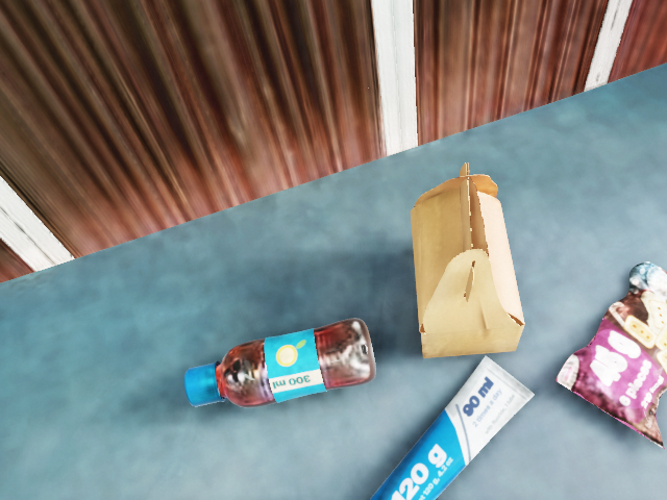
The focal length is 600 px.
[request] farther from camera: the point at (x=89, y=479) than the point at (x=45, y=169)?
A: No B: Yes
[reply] A
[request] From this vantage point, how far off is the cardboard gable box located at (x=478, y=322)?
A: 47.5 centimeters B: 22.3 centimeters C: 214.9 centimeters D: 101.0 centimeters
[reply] A
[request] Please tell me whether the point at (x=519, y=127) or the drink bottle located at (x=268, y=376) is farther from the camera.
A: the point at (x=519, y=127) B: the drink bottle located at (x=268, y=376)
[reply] A
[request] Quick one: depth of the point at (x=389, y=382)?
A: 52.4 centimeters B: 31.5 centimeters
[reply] A
